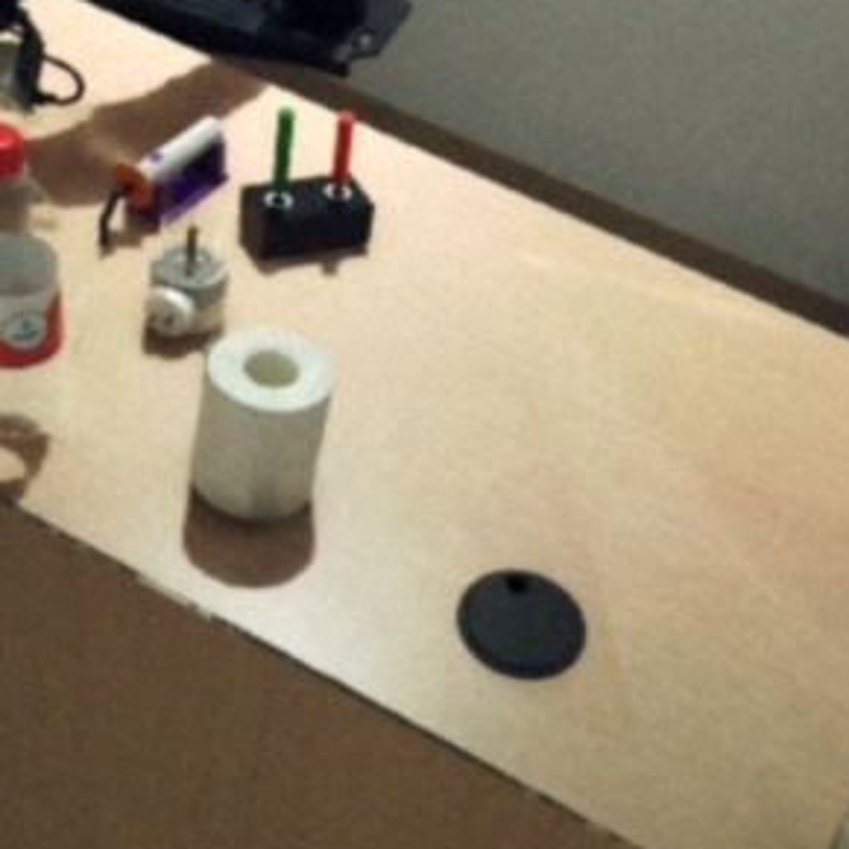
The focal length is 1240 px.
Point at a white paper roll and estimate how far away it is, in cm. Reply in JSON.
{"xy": [279, 452], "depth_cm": 75.9}
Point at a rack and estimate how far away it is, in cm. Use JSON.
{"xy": [300, 212], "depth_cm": 97.6}
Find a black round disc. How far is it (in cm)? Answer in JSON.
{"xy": [505, 619], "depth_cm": 77.7}
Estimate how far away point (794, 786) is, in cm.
73.7
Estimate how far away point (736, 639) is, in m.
0.807
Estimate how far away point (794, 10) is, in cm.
205.1
